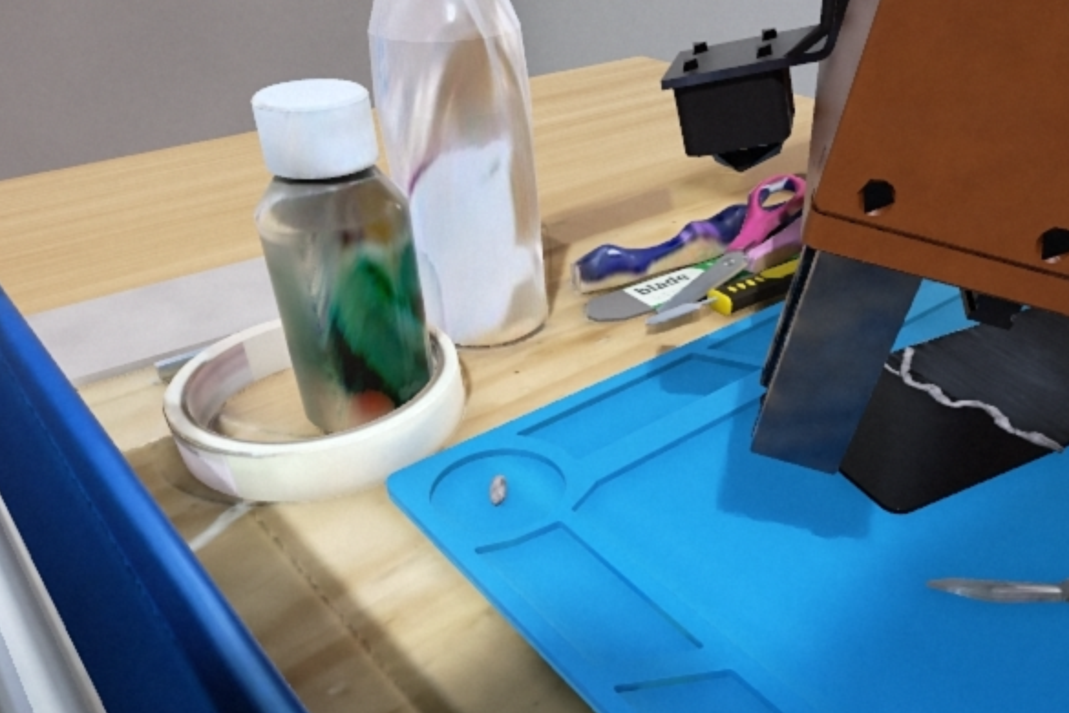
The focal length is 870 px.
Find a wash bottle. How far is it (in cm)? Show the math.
Position in the image: (452, 61)
Edges: (382, 134), (531, 117)
Apparent size = sqrt((531 - 382)^2 + (134 - 117)^2) = 150 px
Actual size: about 5.6 cm
Distance from the camera = focal length * actual size / apparent size = 870 * 5.6 / 150 = 32.5 cm
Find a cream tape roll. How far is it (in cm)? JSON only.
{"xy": [196, 445], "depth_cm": 27.8}
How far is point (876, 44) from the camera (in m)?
0.115
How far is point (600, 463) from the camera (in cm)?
29.2
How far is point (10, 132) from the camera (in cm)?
118.1
